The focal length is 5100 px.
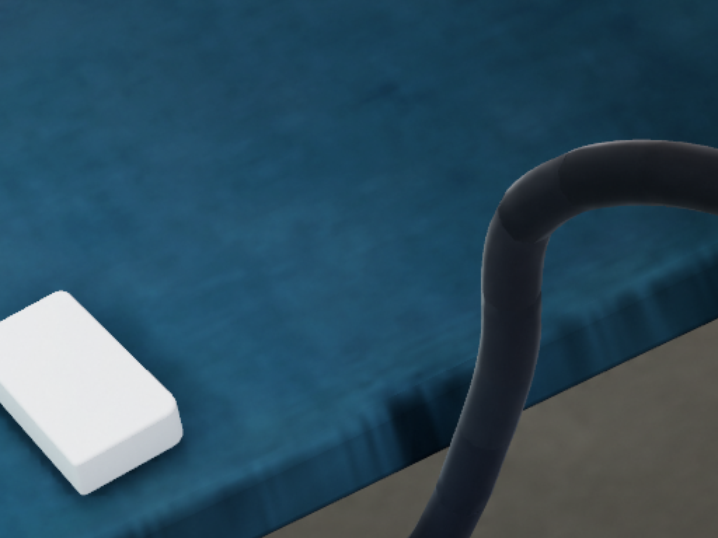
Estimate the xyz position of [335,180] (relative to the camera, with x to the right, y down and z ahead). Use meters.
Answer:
(-0.006, -0.023, 1.316)

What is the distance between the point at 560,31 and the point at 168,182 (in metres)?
0.112

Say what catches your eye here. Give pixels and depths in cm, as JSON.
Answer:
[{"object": "white eraser block", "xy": [89, 407], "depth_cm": 125.2}]

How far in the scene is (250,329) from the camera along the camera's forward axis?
1.281 m

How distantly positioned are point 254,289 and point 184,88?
0.081 meters

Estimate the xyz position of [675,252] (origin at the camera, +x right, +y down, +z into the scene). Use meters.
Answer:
(0.079, -0.004, 1.280)

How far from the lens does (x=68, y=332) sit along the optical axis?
4.171ft

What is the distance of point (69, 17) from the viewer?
4.516ft

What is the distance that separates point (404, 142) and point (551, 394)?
0.083 meters

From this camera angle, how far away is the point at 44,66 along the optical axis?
136.4 centimetres

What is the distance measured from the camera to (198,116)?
134.1cm

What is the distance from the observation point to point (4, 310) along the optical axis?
1299mm

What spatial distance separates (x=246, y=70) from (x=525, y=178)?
239 mm

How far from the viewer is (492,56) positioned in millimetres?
1341

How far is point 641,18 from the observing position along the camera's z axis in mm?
1343
